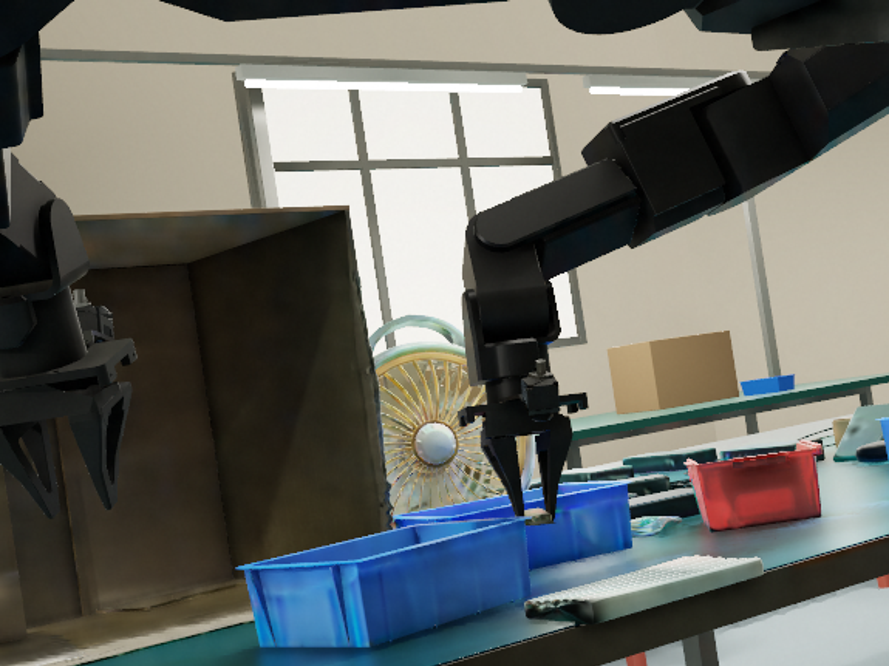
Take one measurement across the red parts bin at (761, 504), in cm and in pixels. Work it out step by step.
Actual span ≈ 12.5 cm
Edges: (695, 497), (817, 477)
Span in pixels = √((817 - 695)² + (497 - 477)²) = 124 px
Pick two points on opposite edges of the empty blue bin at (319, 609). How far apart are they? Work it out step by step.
Actual span ≈ 21.5 cm
Edges: (253, 618), (526, 553)
Span in pixels = √((526 - 253)² + (618 - 553)²) = 281 px
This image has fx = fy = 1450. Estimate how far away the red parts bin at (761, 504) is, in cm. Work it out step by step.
Distance = focal length · actual span / span in pixels = 1450 · 12.5 / 124 = 146.2 cm
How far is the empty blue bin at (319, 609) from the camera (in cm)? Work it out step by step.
Distance = focal length · actual span / span in pixels = 1450 · 21.5 / 281 = 110.9 cm
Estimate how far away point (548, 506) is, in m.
1.208
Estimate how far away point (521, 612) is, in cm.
106.7
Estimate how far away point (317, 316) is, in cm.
138.6
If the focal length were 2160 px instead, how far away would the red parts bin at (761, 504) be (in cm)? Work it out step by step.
Distance = focal length · actual span / span in pixels = 2160 · 12.5 / 124 = 217.7 cm
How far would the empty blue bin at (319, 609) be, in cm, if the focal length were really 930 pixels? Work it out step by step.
Distance = focal length · actual span / span in pixels = 930 · 21.5 / 281 = 71.2 cm
